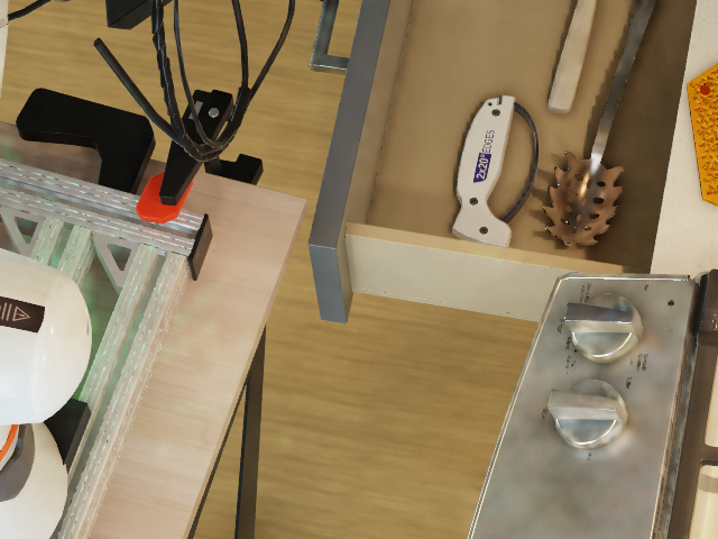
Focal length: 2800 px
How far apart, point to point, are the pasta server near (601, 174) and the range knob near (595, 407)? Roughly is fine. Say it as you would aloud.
thirty-six centimetres

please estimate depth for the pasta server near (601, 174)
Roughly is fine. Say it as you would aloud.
two hundred thirty-five centimetres

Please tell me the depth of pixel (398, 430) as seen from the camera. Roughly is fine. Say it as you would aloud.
three hundred four centimetres

